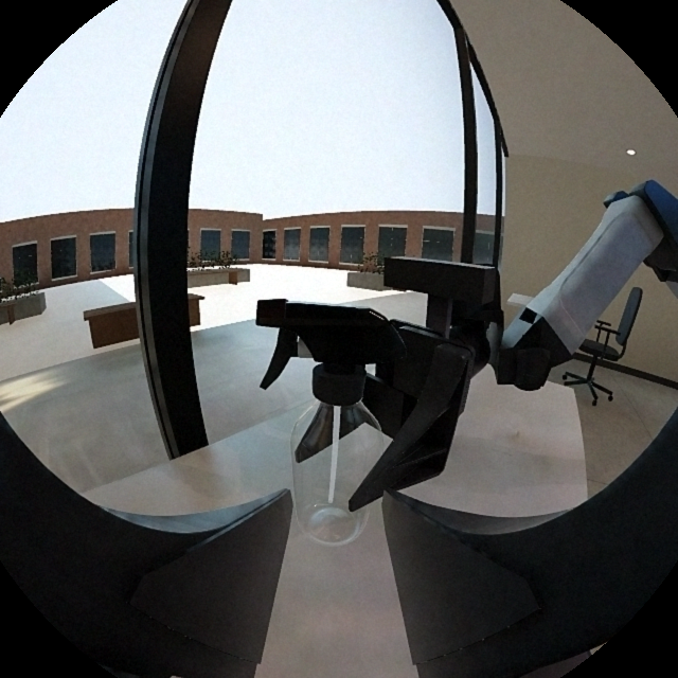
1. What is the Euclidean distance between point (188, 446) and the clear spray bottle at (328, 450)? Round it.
10 inches
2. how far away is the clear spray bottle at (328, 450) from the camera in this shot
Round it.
6 inches
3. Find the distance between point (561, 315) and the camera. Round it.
8 inches
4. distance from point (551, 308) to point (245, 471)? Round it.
13 inches
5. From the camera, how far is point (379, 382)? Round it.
9 inches
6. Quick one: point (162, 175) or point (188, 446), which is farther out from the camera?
point (188, 446)
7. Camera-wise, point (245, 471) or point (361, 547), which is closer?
point (361, 547)
